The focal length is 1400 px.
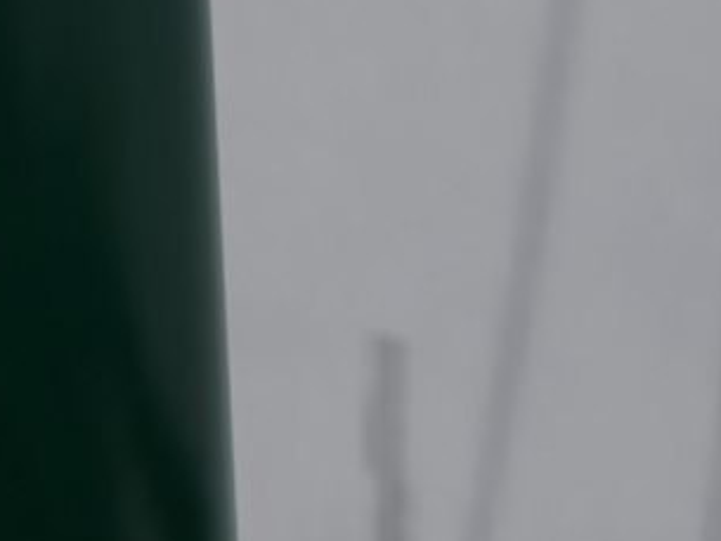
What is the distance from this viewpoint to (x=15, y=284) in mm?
57

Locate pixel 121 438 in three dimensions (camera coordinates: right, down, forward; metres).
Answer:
(-0.011, 0.007, 0.062)

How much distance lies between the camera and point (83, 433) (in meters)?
0.060

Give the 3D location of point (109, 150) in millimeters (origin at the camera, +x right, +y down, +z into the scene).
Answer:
(-10, -5, 56)

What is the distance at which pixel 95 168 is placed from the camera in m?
0.056

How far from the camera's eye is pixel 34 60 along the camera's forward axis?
0.053 metres

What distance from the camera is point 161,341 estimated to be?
6.2 centimetres

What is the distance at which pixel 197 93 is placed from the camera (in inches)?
2.38

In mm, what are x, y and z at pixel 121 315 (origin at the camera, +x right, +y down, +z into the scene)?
(-10, 2, 59)

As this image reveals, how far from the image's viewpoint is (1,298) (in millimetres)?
57

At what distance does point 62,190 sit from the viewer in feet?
0.183

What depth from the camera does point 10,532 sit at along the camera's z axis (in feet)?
0.201
